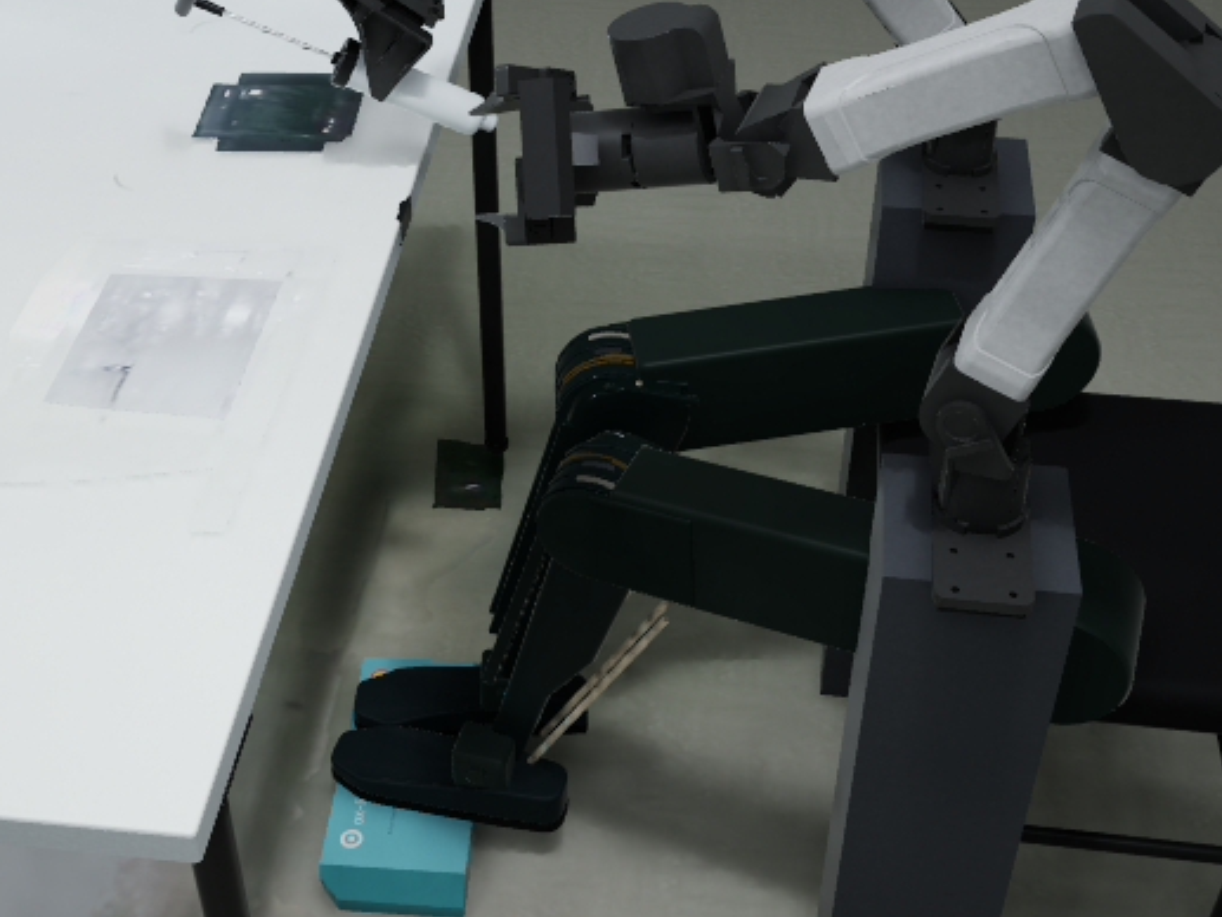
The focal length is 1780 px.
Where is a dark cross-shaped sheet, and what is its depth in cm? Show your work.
Pixel: (296, 116)
Endpoints: (203, 110), (356, 114)
Apparent span = √((356 - 203)² + (114 - 110)²) = 153 px
Actual span ≈ 14.9 cm
Distance = focal length × actual span / apparent span = 1780 × 14.9 / 153 = 173.3 cm
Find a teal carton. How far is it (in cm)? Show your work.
Pixel: (377, 870)
Endpoints: (324, 844), (469, 873)
Apparent span = √((469 - 324)² + (873 - 844)²) = 148 px
Actual span ≈ 16.1 cm
Distance = focal length × actual span / apparent span = 1780 × 16.1 / 148 = 193.6 cm
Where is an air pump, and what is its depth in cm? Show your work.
Pixel: (417, 98)
Endpoints: (397, 84), (496, 124)
Apparent span = √((496 - 397)² + (124 - 84)²) = 107 px
Actual span ≈ 9.6 cm
Distance = focal length × actual span / apparent span = 1780 × 9.6 / 107 = 159.7 cm
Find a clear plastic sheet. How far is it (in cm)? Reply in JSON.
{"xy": [197, 343], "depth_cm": 141.8}
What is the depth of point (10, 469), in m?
1.306
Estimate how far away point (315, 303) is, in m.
1.456
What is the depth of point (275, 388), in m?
1.370
